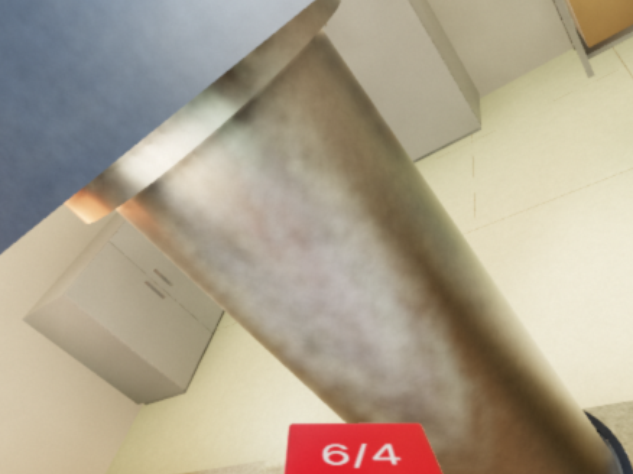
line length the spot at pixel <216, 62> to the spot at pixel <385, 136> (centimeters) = 11.6
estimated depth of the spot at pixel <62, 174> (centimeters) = 17.9
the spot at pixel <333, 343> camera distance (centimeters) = 23.9
